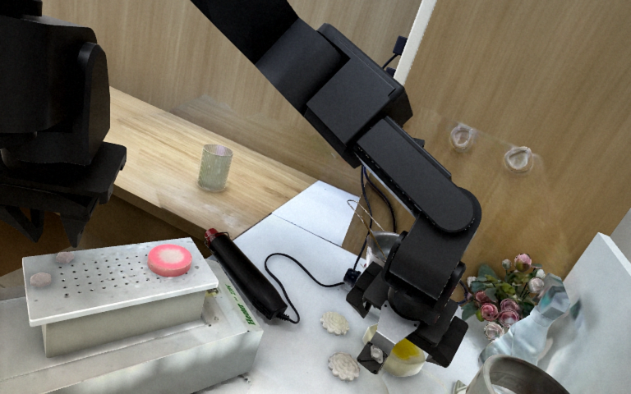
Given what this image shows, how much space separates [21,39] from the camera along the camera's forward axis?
18.8cm

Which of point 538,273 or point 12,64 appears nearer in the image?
point 12,64

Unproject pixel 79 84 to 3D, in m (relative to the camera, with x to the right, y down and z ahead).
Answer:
(-0.153, -0.073, 0.249)

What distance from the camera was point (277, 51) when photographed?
0.497 meters

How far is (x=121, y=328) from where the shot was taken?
1.246 feet

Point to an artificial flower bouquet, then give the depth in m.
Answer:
[502, 314], 0.632 m

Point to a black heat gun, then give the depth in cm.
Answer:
[238,260], 63.3 cm

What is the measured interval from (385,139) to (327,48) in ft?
0.457

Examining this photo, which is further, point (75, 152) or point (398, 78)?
point (398, 78)

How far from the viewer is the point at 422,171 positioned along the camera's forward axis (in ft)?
1.314

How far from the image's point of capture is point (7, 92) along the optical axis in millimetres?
192

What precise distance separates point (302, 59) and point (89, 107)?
0.276 meters

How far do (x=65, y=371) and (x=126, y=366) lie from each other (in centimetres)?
4.9

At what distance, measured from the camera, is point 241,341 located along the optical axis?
0.449 m

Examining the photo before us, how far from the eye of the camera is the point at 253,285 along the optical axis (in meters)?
0.594

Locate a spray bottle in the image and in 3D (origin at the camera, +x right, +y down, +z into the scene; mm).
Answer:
(524, 341), at (315, 217, 578)

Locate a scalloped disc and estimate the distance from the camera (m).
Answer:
(349, 368), 0.541 m

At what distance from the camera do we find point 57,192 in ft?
0.973

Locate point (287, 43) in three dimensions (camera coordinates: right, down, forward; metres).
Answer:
(-0.035, -0.197, 0.492)

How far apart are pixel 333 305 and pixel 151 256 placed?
35.7 centimetres

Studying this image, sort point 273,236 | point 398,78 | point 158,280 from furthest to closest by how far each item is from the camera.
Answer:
point 273,236
point 398,78
point 158,280

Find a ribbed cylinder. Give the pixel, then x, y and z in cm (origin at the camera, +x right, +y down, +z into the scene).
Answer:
(214, 176), at (-23.5, -4.8, 88.7)
